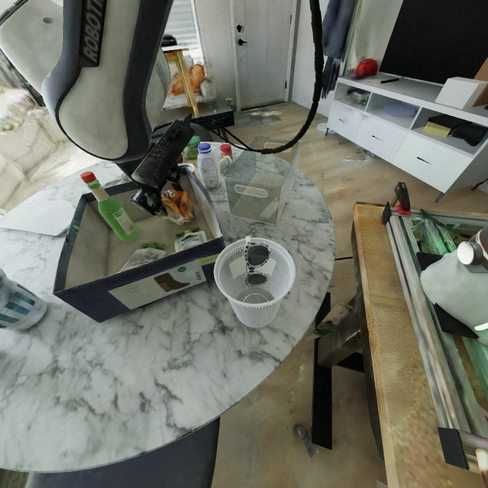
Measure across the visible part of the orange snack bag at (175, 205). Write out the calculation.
Real size ≈ 8.2 cm
Endpoints: (175, 190), (176, 222)
Size in the image = sqrt((176 - 175)^2 + (222 - 190)^2) = 32 px
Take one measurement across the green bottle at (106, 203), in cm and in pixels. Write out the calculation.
Real size ≈ 16.0 cm
Endpoints: (90, 182), (133, 238)
Size in the image = sqrt((133 - 90)^2 + (238 - 182)^2) = 71 px
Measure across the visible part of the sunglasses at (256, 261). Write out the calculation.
Real size ≈ 3.8 cm
Endpoints: (245, 261), (267, 261)
Size in the image = 267 - 245 = 22 px
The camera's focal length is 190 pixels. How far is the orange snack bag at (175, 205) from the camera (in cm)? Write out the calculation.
Distance from the camera = focal length * real size / size in the image = 190 * 8.2 / 32 = 48.7 cm
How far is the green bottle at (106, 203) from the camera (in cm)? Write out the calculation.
Distance from the camera = focal length * real size / size in the image = 190 * 16.0 / 71 = 42.8 cm
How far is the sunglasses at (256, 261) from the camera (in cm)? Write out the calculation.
Distance from the camera = focal length * real size / size in the image = 190 * 3.8 / 22 = 32.8 cm
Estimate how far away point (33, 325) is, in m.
0.394
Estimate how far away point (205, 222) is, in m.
0.549
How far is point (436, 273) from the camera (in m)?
0.365
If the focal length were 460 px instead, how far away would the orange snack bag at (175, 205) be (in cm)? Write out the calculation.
Distance from the camera = focal length * real size / size in the image = 460 * 8.2 / 32 = 117.9 cm
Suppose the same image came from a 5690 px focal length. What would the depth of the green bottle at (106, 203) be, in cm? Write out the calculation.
Distance from the camera = focal length * real size / size in the image = 5690 * 16.0 / 71 = 1282.3 cm
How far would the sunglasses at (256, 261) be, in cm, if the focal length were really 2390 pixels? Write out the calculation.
Distance from the camera = focal length * real size / size in the image = 2390 * 3.8 / 22 = 412.8 cm
